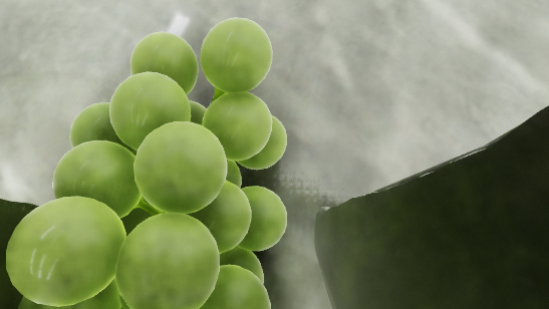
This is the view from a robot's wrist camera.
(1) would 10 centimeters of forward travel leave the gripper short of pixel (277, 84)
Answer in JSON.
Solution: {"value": false}
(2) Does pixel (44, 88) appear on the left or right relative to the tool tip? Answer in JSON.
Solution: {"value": "left"}
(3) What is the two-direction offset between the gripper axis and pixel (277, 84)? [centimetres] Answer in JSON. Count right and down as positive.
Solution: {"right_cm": 2.8, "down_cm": -2.0}
